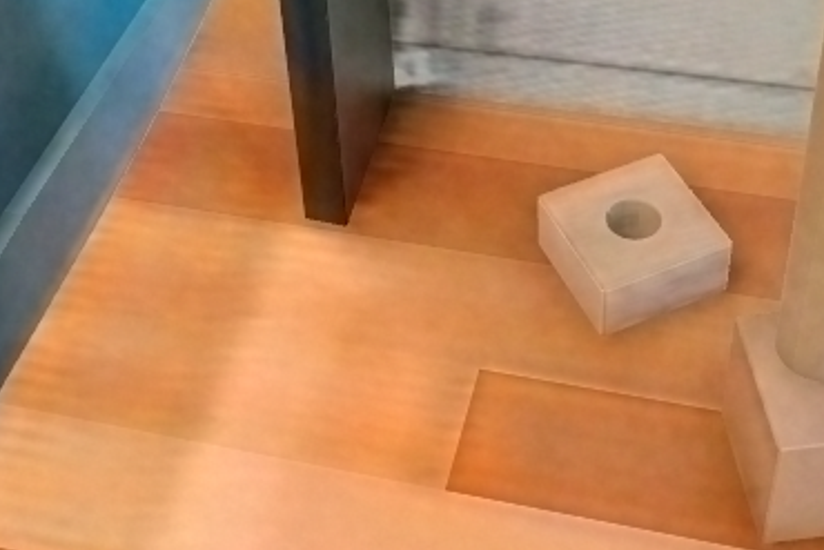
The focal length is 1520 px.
> Not the length, the width: how wide is the square block at [642, 232]?
Options: 6 cm | 3 cm
3 cm
> Range to the square block at [642, 232]?
Options: 3 cm | 32 cm | 15 cm | 7 cm
32 cm
